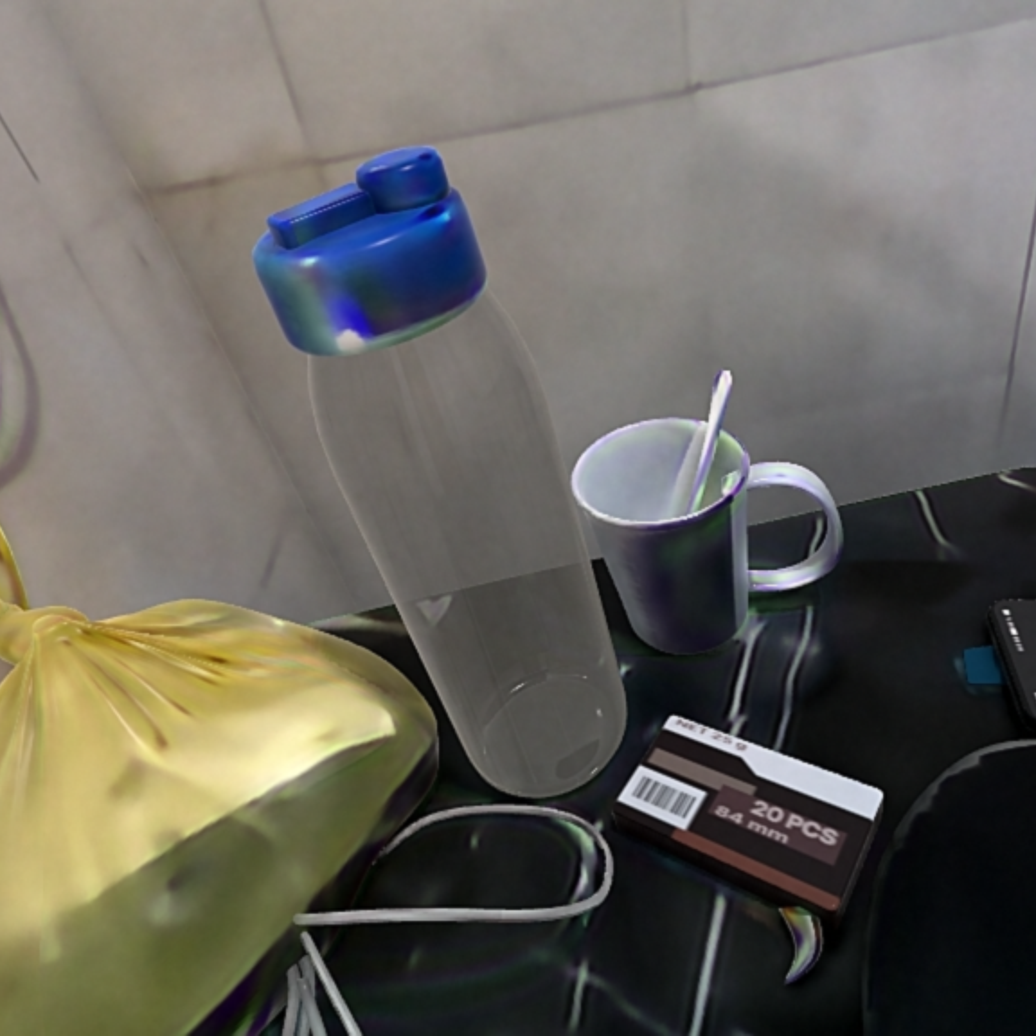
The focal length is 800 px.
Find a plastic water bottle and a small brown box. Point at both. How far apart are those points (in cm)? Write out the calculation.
Plastic water bottle: pixel (500, 669), depth: about 30.1 cm
Small brown box: pixel (776, 812), depth: about 31.5 cm
Difference in the image plane: about 12.2 cm
Depth difference = 31.5 - 30.1 = 1.4 cm
Total distance = sqrt(difference in the image plane^2 + depth difference^2) = sqrt(12.2^2 + 1.4^2) = 12.3 cm
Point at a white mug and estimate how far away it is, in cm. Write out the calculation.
Position in the image: (673, 610)
Edge pixels: (606, 565), (814, 473)
Size in pixels = sqrt((814 - 606)^2 + (565 - 473)^2) = 227 px
Physical size: about 10.6 cm
Depth = focal length * physical size / size in pixels = 800 * 10.6 / 227 = 37.4 cm
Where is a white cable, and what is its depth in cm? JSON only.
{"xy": [563, 912], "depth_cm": 26.5}
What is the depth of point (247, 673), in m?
0.333
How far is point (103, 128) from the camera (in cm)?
59.8
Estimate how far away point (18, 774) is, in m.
0.293
